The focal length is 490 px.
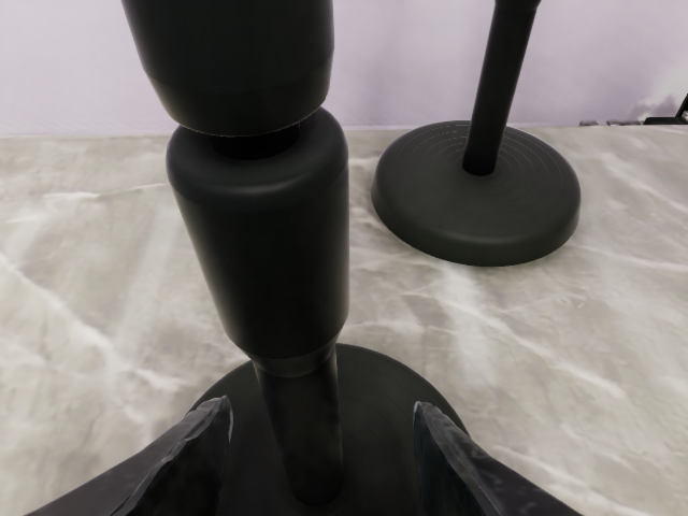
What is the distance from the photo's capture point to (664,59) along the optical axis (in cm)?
36.5

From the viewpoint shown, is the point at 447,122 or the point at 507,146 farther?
the point at 447,122

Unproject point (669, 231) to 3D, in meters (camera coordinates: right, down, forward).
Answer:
(0.170, -0.014, 0.257)

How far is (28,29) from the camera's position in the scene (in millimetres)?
350

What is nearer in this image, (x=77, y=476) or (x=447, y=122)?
(x=77, y=476)

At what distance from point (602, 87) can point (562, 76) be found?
35 millimetres

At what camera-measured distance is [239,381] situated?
0.182 meters

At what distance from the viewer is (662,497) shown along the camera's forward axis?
169 mm

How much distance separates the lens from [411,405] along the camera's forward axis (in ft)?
0.571

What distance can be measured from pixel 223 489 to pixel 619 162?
28.2cm

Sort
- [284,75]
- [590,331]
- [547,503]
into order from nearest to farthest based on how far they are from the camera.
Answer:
[284,75] → [547,503] → [590,331]

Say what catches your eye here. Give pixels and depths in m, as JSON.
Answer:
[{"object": "black stand", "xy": [443, 200], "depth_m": 0.249}]

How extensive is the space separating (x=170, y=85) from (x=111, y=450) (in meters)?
0.174

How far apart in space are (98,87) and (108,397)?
0.921ft

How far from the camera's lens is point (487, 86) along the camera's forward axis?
22.6 cm

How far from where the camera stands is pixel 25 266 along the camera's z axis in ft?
0.813

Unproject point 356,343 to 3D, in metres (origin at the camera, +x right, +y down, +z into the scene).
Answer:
(0.005, 0.037, 0.213)

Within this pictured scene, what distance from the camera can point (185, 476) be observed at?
0.335 ft
